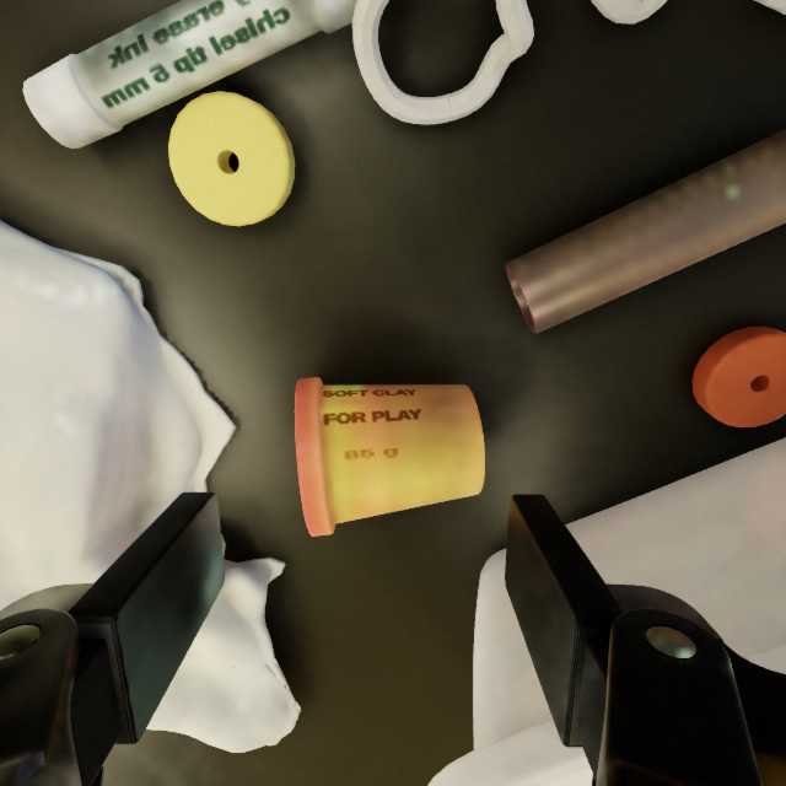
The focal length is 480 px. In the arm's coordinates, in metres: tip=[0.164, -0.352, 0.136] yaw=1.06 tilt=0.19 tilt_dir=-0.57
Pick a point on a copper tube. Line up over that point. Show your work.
Copper tube: at (601, 267)
Spot straight below the gripper: (375, 427)
Gap right in the picture ≈ 0.065 m
Gap up in the picture ≈ 0.045 m
Picture right, in the arm's axes = (cos(yaw), sin(yaw)) = (cos(1.06), sin(1.06)) = (0.489, 0.872)
Picture up, in the arm's axes = (-sin(yaw), cos(yaw)) = (-0.872, 0.489)
Move = gap right × picture right + gap up × picture up = 0.065 × (0.489, 0.872) + 0.045 × (-0.872, 0.489) = (-0.007, 0.079) m
New position = tip + move = (0.164, -0.352) + (-0.007, 0.079) = (0.157, -0.273) m
Length of the move = √((-0.007)² + 0.079²) = 0.079 m
Already lined up (within 0.02 m)? 0.079 ≥ 0.02, so no
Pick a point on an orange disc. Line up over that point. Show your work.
Orange disc: at (754, 372)
Spot straight below the gripper: (375, 427)
Gap right in the picture ≈ 0.130 m
Gap up in the picture ≈ 0.006 m
Picture right, in the arm's axes = (cos(yaw), sin(yaw)) = (cos(1.06), sin(1.06)) = (0.489, 0.872)
Picture up, in the arm's axes = (-sin(yaw), cos(yaw)) = (-0.872, 0.489)
Move = gap right × picture right + gap up × picture up = 0.130 × (0.489, 0.872) + 0.006 × (-0.872, 0.489) = (0.058, 0.116) m
New position = tip + move = (0.164, -0.352) + (0.058, 0.116) = (0.222, -0.236) m
Length of the move = √(0.058² + 0.116²) = 0.130 m
Already lined up (within 0.02 m)? 0.130 ≥ 0.02, so no
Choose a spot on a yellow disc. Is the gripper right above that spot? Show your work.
Yellow disc: at (265, 188)
Spot straight below the gripper: (375, 427)
Gap right in the picture ≈ -0.032 m
Gap up in the picture ≈ 0.066 m
Picture right, in the arm's axes = (cos(yaw), sin(yaw)) = (cos(1.06), sin(1.06)) = (0.489, 0.872)
Picture up, in the arm's axes = (-sin(yaw), cos(yaw)) = (-0.872, 0.489)
Move = gap right × picture right + gap up × picture up = -0.032 × (0.489, 0.872) + 0.066 × (-0.872, 0.489) = (-0.073, 0.004) m
New position = tip + move = (0.164, -0.352) + (-0.073, 0.004) = (0.091, -0.348) m
Length of the move = √((-0.073)² + 0.004²) = 0.073 m
Lined up (within 0.02 m)? 0.073 ≥ 0.02, so no
